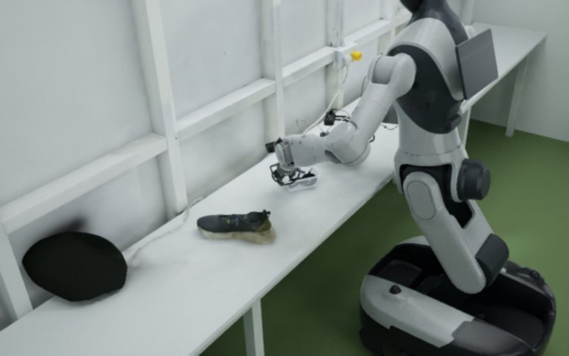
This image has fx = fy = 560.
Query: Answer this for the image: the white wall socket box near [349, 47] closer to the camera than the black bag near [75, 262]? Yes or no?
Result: no
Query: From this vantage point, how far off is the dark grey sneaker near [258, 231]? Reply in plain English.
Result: Its depth is about 189 centimetres.
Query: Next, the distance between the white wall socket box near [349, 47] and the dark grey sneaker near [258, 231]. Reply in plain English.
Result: Just about 117 centimetres.
